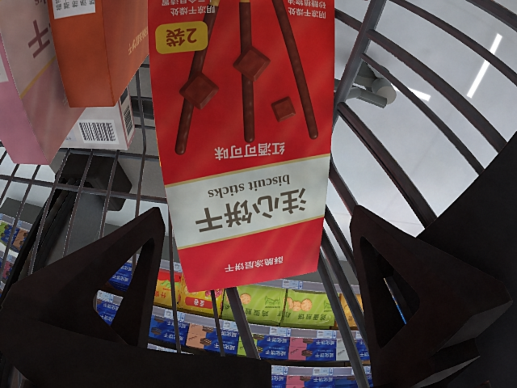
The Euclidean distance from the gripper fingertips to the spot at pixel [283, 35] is 8.1 centimeters.
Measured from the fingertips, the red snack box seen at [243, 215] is 1.1 centimeters away.
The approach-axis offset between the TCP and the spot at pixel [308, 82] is 2.6 centimeters.
